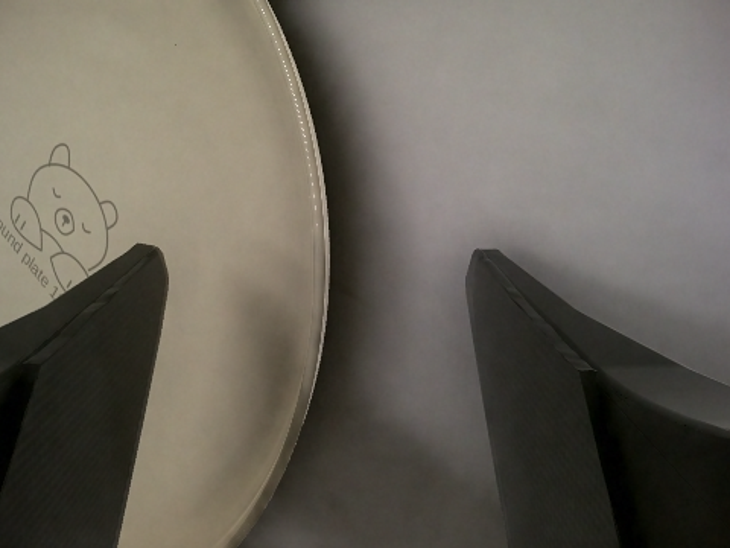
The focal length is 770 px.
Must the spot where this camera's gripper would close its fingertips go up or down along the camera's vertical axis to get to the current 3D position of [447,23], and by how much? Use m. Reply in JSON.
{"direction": "up", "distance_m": 0.043}

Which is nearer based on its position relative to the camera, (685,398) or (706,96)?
(685,398)

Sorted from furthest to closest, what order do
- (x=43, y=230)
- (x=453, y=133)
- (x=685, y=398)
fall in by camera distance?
(x=43, y=230)
(x=453, y=133)
(x=685, y=398)

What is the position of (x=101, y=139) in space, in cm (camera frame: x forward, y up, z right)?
(19.9, 3.5, -6.9)

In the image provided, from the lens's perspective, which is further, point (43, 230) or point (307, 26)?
point (43, 230)

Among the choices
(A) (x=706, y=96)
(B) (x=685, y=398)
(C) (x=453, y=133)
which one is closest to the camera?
(B) (x=685, y=398)

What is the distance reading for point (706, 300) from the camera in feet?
0.466

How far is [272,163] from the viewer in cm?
17.3

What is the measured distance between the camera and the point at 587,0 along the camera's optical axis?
0.144 meters

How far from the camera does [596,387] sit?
0.294ft

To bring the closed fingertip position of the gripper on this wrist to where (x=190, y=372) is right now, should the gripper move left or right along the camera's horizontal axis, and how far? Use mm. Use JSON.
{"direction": "left", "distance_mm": 36}

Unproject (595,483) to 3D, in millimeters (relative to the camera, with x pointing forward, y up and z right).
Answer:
(87, -23, 26)

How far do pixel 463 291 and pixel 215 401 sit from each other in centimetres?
7.1

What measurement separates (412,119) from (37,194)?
0.114 m

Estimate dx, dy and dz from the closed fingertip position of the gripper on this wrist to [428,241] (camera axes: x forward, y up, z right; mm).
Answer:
(22, 0, 22)

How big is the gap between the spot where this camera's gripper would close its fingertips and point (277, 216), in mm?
34

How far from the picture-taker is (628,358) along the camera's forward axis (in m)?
0.094

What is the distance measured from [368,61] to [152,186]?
0.065 metres

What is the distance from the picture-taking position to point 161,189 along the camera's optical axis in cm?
19.2

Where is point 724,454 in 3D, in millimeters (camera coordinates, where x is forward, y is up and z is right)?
(63, -14, 29)

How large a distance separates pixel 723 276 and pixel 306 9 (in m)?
0.102

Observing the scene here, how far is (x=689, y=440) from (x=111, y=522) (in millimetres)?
91

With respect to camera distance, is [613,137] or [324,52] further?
[324,52]

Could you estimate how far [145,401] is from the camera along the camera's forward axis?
13.9 cm

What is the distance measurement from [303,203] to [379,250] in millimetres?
20

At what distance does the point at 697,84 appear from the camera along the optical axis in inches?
5.42

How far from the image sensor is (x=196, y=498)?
19.3 cm
